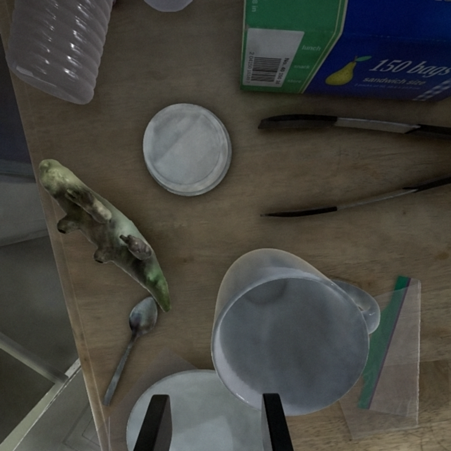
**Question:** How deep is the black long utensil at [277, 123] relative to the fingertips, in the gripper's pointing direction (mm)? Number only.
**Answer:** 128

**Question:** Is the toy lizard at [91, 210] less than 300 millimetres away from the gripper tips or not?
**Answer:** Yep

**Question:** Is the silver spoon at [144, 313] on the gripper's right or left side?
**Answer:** left

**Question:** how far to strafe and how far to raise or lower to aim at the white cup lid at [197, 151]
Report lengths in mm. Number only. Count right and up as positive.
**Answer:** [-23, 133]

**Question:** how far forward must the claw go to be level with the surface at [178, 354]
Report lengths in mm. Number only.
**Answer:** 148

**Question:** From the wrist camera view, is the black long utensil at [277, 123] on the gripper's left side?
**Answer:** Nope

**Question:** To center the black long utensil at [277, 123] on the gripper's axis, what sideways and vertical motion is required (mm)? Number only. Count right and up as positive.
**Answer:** [51, 158]

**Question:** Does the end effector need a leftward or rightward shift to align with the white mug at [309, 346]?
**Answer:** right

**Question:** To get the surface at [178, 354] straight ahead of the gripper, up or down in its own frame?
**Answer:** down

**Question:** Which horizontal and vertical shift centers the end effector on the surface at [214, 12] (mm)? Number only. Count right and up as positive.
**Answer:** [-7, 264]

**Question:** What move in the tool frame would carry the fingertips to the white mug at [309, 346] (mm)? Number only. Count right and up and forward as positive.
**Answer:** [71, -28, 78]

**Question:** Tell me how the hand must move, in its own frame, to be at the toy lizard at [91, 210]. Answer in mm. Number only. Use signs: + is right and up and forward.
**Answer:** [-101, 81, 89]

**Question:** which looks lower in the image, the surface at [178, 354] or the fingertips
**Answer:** The fingertips

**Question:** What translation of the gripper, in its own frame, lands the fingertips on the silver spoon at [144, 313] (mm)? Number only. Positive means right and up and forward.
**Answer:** [-88, -39, 147]

